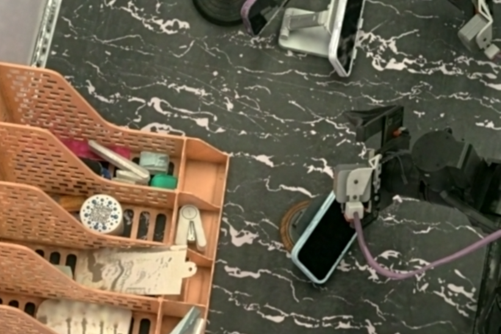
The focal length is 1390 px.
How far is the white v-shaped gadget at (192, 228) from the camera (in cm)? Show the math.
Physical span ≈ 5.3 cm
Edges: (190, 242), (196, 207)
Span in the image = √((196 - 190)² + (242 - 207)²) = 36 px
Depth = focal length × physical span / span in the image = 1390 × 5.3 / 36 = 204.6 cm
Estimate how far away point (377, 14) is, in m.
2.13
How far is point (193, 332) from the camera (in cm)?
191.4
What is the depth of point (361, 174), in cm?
168.0
